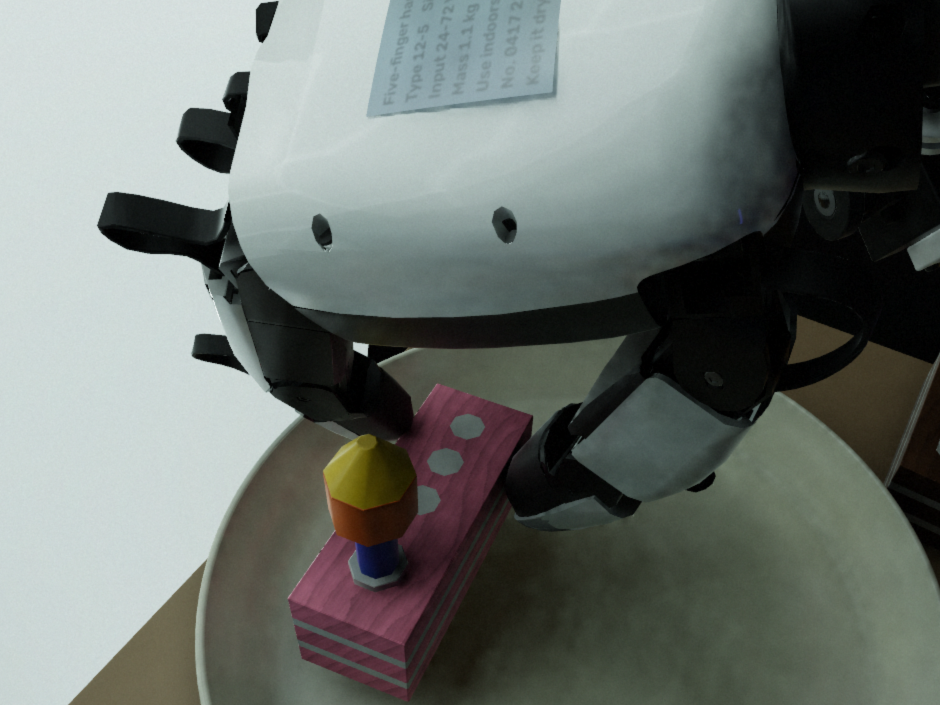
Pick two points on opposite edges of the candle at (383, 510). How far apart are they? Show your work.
Actual span ≈ 1.8 cm
Endpoints: (332, 519), (417, 505)
Span in the image = √((417 − 332)² + (519 − 505)²) = 86 px
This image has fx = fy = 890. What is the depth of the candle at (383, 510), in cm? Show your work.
Distance = focal length × actual span / span in the image = 890 × 1.8 / 86 = 18.6 cm
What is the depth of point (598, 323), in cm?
14.1
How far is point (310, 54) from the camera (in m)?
0.142
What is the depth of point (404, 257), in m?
0.132
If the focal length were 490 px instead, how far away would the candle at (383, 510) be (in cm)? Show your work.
Distance = focal length × actual span / span in the image = 490 × 1.8 / 86 = 10.3 cm
